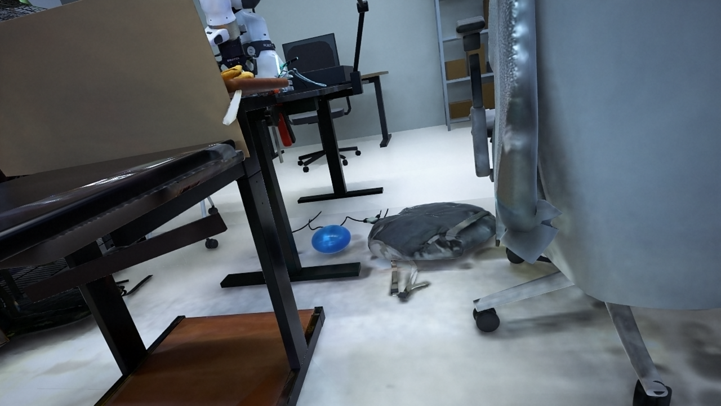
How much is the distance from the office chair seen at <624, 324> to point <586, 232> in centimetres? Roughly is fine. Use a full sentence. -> Point <586, 232> lies at a distance from the office chair seen at <624, 324> of about 38 centimeters.
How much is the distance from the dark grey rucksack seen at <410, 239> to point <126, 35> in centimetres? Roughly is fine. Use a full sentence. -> Point <126, 35> lies at a distance from the dark grey rucksack seen at <410, 239> of about 104 centimeters.
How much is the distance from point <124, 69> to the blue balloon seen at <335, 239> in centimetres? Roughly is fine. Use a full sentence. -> The blue balloon seen at <335, 239> lies at a distance from point <124, 69> of about 103 centimeters.
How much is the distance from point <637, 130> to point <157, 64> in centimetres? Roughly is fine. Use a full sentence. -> Point <157, 64> lies at a distance from point <637, 130> of about 75 centimeters.
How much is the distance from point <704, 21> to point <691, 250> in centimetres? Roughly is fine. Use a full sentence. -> Point <691, 250> lies at a distance from point <704, 21> of about 30 centimeters.
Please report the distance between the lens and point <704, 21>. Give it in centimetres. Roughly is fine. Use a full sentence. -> Looking through the camera, point <704, 21> is about 45 centimeters away.
